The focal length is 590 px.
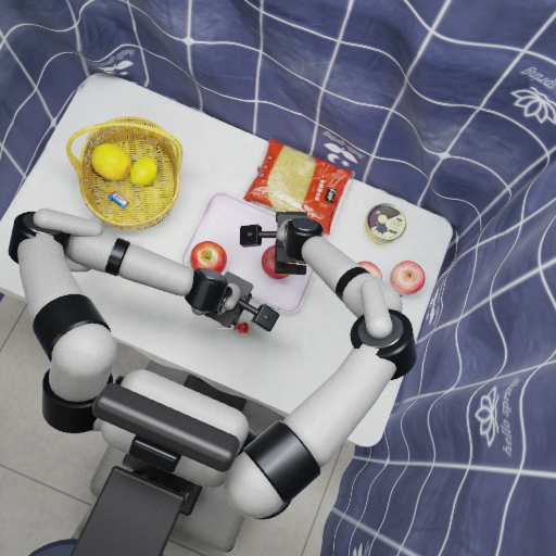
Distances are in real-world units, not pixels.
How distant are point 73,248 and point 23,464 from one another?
124.6 cm

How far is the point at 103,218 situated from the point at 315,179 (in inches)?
20.13

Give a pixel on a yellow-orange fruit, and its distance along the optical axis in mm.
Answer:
(104,164), 1341 mm

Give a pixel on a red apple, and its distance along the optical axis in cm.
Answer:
(400, 280), 135.7 cm

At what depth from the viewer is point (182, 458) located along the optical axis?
811 millimetres

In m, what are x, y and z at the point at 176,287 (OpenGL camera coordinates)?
(-0.173, -0.016, -1.002)

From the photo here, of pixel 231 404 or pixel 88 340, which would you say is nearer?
pixel 88 340

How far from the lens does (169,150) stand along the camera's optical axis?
4.619ft

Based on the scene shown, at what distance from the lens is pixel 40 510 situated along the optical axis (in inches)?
73.87

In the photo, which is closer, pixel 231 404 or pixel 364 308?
pixel 364 308

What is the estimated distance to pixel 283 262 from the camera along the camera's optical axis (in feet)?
3.948

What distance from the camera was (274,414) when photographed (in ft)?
6.061

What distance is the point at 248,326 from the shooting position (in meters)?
1.330

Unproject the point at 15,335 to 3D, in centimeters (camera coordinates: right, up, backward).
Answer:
(-89.9, -19.5, -201.3)

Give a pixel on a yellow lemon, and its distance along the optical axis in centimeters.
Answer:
(138,176), 136.2 centimeters

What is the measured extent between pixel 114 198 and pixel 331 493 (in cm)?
123.2

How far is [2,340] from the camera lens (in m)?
2.004

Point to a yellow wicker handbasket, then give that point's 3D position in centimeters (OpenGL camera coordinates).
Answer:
(117, 138), at (-38.8, 33.8, -142.4)

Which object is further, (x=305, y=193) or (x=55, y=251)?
(x=305, y=193)

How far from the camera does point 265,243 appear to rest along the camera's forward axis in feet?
4.621

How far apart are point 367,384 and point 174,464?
0.879ft
